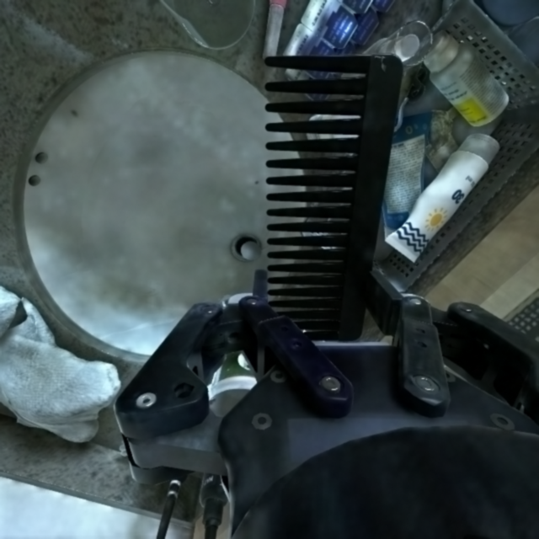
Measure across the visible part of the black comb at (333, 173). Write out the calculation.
True span ≈ 15.1 cm
Endpoints: (333, 54), (333, 341)
Span in pixels = 341 - 54 = 287 px
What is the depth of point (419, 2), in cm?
26.0
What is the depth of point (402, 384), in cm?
7.6
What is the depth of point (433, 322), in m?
0.12
